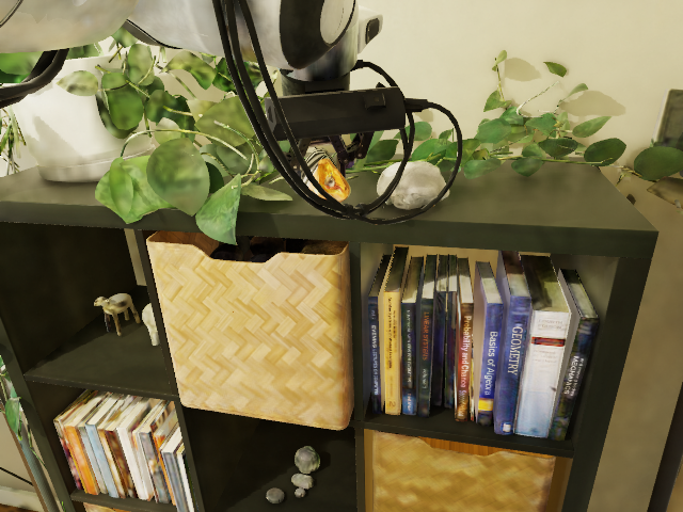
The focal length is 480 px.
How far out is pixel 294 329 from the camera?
2.401ft

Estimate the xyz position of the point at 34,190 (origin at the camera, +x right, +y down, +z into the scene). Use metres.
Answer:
(-0.540, -0.116, 0.844)

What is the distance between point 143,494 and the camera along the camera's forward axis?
3.589 feet

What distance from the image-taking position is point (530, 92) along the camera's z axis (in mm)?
917

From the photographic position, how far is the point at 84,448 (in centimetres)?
106.8

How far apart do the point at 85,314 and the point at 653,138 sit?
126.2 centimetres

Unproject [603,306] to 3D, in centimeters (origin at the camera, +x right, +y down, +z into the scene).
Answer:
(35.9, 6.9, 65.6)

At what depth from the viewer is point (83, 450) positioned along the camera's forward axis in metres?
1.065

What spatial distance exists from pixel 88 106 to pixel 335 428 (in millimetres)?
687

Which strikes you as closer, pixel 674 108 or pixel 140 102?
pixel 140 102

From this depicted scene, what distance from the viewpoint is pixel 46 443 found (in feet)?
3.451

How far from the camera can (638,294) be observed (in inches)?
24.52

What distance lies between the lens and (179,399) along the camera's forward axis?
901mm

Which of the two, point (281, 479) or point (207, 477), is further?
point (281, 479)

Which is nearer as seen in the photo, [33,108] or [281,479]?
[33,108]

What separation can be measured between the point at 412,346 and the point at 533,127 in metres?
0.457

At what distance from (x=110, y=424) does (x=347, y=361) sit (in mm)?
618
